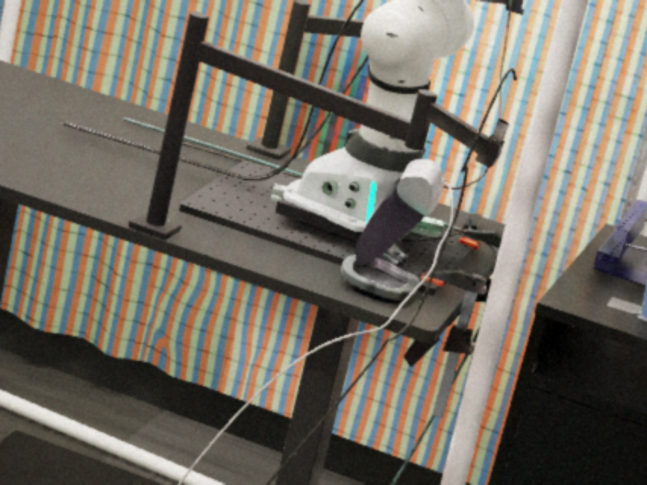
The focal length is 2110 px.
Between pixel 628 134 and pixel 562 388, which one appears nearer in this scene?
pixel 562 388

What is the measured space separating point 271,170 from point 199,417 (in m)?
1.199

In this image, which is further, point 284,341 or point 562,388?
point 284,341

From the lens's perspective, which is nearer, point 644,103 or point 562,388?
point 562,388

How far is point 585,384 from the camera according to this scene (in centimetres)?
328.9

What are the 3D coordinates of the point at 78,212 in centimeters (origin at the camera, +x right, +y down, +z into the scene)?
(-39.8, -4.8, 343.1)

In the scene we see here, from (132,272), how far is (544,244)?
953 millimetres

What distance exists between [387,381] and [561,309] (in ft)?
4.628

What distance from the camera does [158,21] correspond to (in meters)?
4.572

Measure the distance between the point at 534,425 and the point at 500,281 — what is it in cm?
53.2

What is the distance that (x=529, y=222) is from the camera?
2804mm

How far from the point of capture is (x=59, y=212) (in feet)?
11.290

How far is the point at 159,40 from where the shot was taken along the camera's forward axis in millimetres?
4581

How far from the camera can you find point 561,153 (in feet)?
14.280

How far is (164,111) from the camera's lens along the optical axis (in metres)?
4.630

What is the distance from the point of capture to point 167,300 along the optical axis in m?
4.764

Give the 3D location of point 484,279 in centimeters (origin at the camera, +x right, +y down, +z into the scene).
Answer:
(26.0, 6.0, 342.5)

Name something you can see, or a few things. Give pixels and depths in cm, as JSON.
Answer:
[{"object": "blue tool holder", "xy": [620, 259], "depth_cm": 352.3}]
